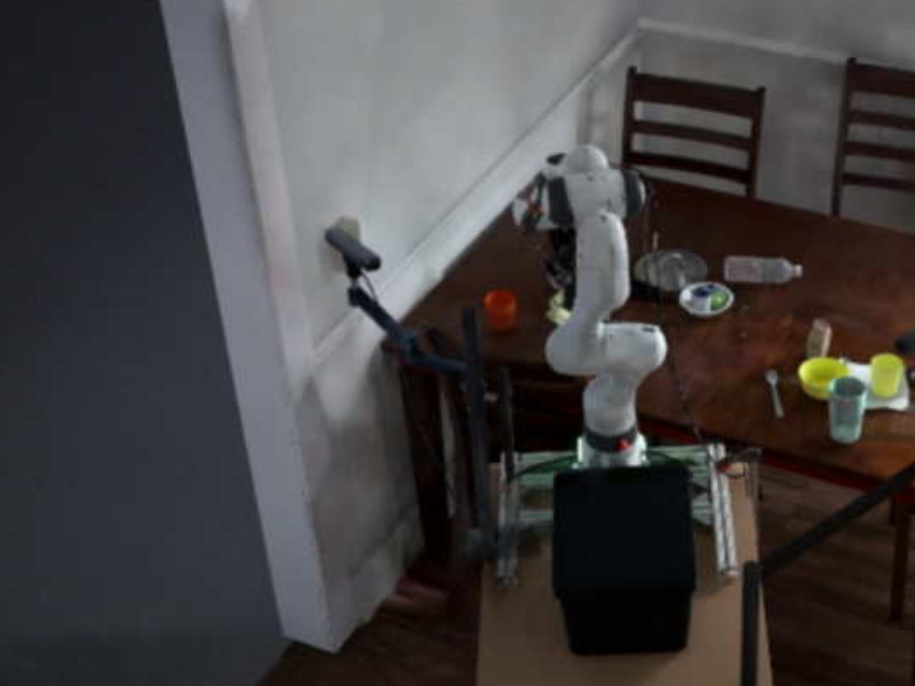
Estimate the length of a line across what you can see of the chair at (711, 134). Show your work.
Real size ≈ 41.6 cm
Endpoints: (623, 121), (761, 142)
Size in the image = √((761 − 623)² + (142 − 121)²) = 140 px
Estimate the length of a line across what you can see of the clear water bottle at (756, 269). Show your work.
Real size ≈ 18.0 cm
Endpoints: (724, 269), (794, 269)
Size in the image = 794 − 724 = 70 px
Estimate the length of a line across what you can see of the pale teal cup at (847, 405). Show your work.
Real size ≈ 15.4 cm
Endpoints: (847, 377), (847, 443)
Size in the image = 443 − 377 = 66 px
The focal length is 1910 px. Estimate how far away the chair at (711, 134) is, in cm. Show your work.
Depth = focal length × real size / size in the image = 1910 × 41.6 / 140 = 567.5 cm
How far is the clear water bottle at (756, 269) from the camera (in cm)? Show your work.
Depth = focal length × real size / size in the image = 1910 × 18.0 / 70 = 491.1 cm
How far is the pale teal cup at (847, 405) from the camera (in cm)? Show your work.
Depth = focal length × real size / size in the image = 1910 × 15.4 / 66 = 445.7 cm
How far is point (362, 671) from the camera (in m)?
4.989
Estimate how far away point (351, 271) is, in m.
4.129
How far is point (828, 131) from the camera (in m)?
5.787
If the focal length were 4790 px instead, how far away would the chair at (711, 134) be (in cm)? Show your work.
Depth = focal length × real size / size in the image = 4790 × 41.6 / 140 = 1423.3 cm
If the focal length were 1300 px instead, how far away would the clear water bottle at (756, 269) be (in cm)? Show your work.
Depth = focal length × real size / size in the image = 1300 × 18.0 / 70 = 334.3 cm
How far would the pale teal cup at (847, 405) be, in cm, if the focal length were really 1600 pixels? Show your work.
Depth = focal length × real size / size in the image = 1600 × 15.4 / 66 = 373.3 cm
